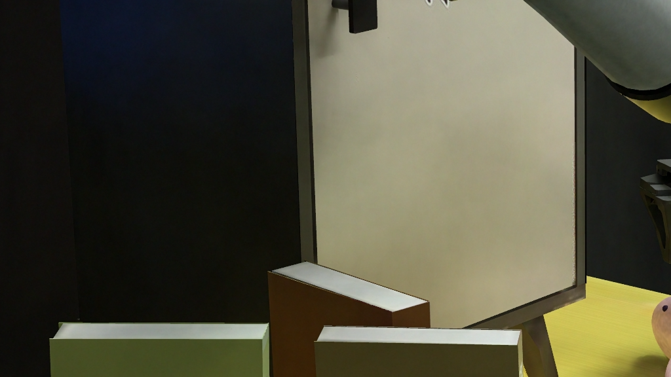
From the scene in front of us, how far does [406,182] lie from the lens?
6.861ft

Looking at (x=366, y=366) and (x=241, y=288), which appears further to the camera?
(x=241, y=288)

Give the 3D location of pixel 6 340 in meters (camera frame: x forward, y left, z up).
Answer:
(2.380, 0.344, -0.159)

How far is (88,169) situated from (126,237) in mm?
78

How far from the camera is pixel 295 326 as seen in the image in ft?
6.314

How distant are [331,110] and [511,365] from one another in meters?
0.356

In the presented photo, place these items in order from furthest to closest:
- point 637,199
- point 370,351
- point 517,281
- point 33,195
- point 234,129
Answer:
point 637,199
point 33,195
point 517,281
point 234,129
point 370,351

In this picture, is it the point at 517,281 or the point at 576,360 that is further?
the point at 576,360

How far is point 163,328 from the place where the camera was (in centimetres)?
179.7

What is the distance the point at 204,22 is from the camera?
6.663 feet

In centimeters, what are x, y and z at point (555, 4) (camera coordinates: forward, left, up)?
(150.0, -14.5, 12.1)

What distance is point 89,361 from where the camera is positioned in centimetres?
178.2

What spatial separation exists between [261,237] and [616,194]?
52.00 inches

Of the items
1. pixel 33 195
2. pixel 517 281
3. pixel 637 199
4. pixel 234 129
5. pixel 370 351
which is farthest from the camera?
pixel 637 199

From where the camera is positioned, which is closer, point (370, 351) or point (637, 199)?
point (370, 351)

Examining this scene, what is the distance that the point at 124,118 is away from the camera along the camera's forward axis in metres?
2.139

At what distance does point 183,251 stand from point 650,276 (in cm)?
129.8

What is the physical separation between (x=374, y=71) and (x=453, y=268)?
23.2 centimetres

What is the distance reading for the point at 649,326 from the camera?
102.21 inches

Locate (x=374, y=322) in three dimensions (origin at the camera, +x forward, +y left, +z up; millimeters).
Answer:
(1840, -31, -108)

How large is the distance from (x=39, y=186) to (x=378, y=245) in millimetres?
473

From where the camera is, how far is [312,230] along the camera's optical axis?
6.621ft

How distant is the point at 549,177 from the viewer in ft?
7.359
